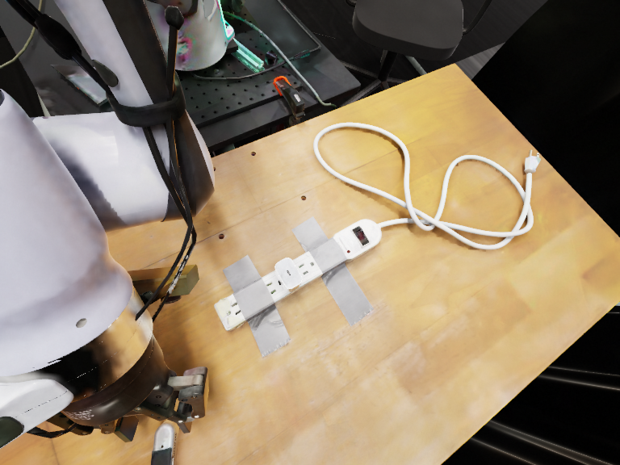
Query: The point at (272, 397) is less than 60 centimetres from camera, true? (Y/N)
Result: Y
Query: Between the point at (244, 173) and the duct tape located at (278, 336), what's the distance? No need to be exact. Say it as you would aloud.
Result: twenty-nine centimetres
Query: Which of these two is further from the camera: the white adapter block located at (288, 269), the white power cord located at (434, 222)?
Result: the white power cord
